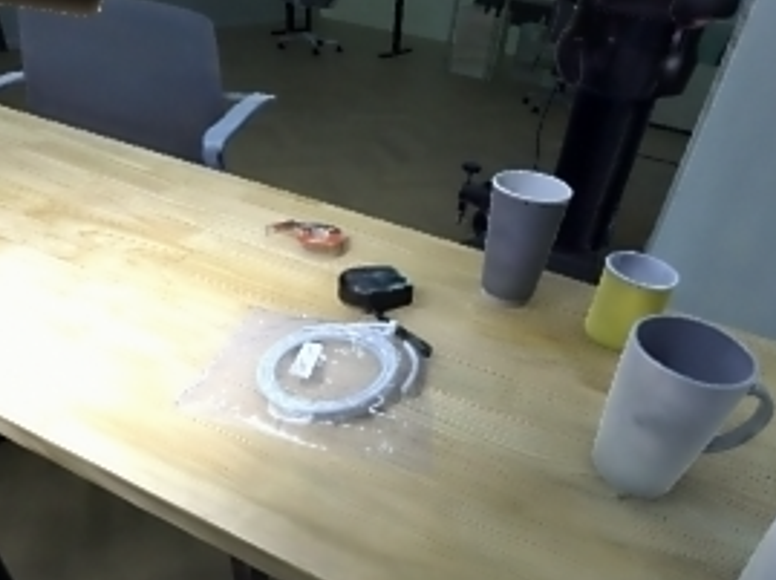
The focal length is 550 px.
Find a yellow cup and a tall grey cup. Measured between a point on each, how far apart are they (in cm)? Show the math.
Yellow cup: pixel (638, 287), depth ~ 54.2 cm
Tall grey cup: pixel (517, 220), depth ~ 56.6 cm
Difference across the image ~ 13.6 cm
Depth difference = 56.6 - 54.2 = 2.4 cm
Distance = sqrt(difference across the image**2 + depth difference**2) = sqrt(13.6**2 + 2.4**2) = 13.8 cm
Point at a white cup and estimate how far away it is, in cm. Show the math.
Position in the image: (685, 365)
Edge pixels: (660, 496), (716, 326)
Span in pixels = sqrt((716 - 660)**2 + (496 - 326)**2) = 179 px
Real span ~ 13.8 cm
Distance = focal length * real span / span in pixels = 550 * 13.8 / 179 = 42.4 cm
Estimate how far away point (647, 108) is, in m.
1.732
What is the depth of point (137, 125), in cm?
137.8
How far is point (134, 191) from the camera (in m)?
0.775
